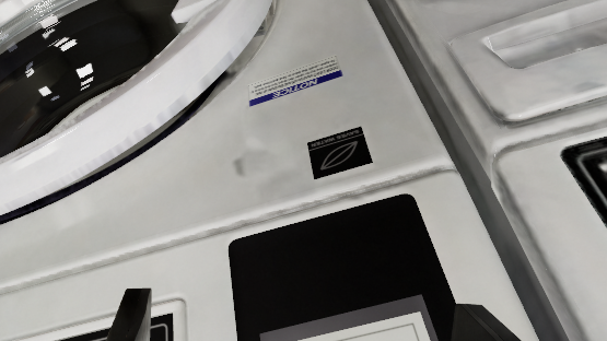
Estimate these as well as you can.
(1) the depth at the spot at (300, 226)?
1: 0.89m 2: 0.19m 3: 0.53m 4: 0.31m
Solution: 4
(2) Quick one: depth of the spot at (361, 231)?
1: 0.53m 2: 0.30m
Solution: 2
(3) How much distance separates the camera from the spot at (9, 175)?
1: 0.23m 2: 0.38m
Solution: 2
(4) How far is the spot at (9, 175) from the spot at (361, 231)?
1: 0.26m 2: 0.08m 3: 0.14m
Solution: 1
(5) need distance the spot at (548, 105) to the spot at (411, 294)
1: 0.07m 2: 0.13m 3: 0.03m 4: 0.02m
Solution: 2
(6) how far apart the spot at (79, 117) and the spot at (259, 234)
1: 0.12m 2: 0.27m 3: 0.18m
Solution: 3
